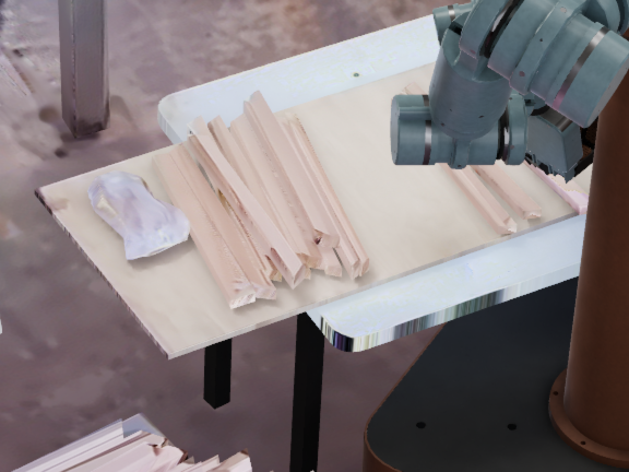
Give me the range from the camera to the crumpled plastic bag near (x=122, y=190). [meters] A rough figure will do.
3.9

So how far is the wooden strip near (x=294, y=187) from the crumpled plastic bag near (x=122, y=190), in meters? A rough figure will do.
0.2

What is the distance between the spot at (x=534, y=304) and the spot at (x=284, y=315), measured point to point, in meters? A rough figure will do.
0.4

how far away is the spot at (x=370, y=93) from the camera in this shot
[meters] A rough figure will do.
4.2

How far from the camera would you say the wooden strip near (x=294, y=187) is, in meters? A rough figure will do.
4.0

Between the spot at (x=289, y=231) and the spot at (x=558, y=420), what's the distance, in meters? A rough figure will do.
0.4

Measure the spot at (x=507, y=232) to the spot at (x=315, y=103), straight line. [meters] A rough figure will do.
0.3

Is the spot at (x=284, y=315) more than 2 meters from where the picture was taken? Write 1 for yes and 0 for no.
1

